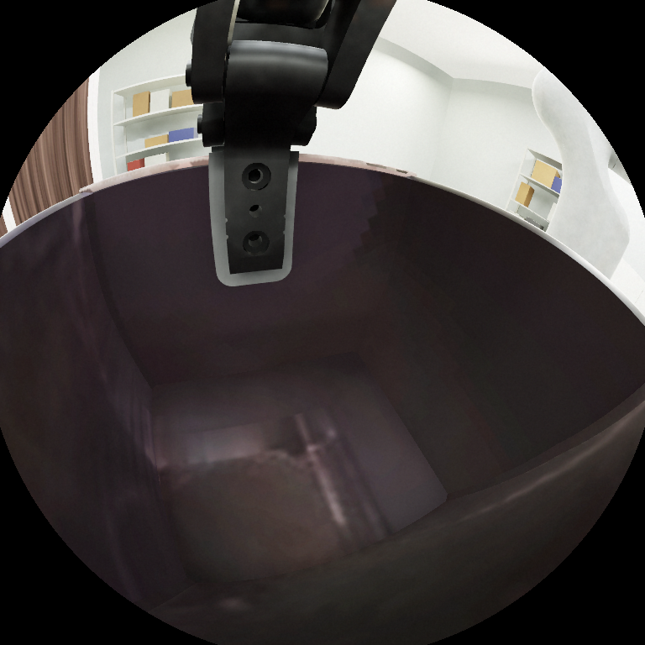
[request] For the point at (375, 381) and the point at (293, 436), how much farther from the camera is the first in centimeters?
[reply] Measured from the camera, the point at (375, 381) sits behind the point at (293, 436) by 2.7 centimetres.
[request] Tell me if the point at (240, 449) is nearer to the camera than 5.1 centimetres. (Y/N)
[reply] N
[request] What's the camera's distance to the point at (370, 209) in centimeters?
[reply] The scene depth at the point at (370, 209) is 7.2 centimetres.
[request] distance from camera to the point at (365, 416) in centimeters?
[reply] The point at (365, 416) has a depth from the camera of 10.1 centimetres.
